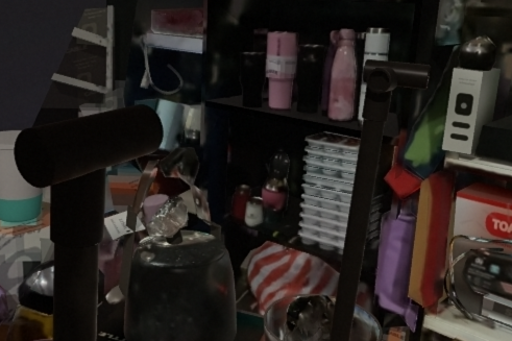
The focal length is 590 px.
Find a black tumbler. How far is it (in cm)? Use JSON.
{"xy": [303, 71], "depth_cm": 180.9}
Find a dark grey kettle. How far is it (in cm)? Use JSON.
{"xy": [159, 298], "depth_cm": 61.5}
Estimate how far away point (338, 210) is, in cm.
175.0
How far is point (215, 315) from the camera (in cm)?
62.8
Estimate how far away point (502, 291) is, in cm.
140.8
